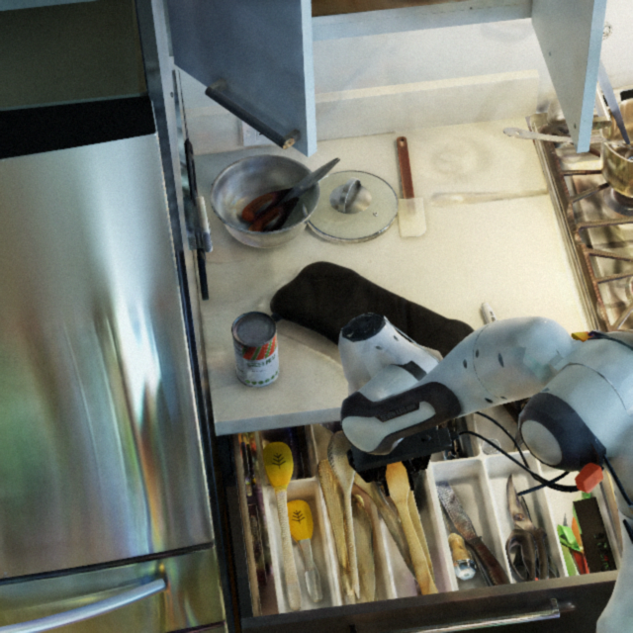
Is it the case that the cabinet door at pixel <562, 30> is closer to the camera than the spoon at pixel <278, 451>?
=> Yes.
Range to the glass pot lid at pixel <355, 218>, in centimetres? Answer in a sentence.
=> I'd say 328cm.
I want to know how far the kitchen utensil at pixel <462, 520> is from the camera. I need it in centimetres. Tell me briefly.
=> Close to 305cm.
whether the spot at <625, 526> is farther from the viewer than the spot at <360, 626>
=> No.
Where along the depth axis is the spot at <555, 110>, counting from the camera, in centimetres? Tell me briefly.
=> Roughly 341cm from the viewpoint.
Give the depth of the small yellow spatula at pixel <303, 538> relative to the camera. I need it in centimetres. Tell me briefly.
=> 305cm or so.
